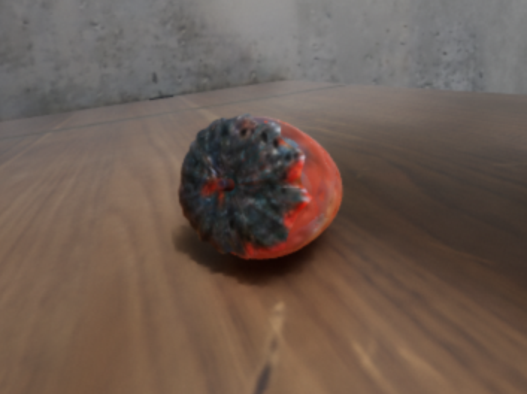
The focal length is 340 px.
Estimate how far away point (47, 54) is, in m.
0.579
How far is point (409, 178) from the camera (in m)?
0.134
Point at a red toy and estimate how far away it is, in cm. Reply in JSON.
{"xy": [262, 184], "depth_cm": 7.6}
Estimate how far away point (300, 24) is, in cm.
66.0
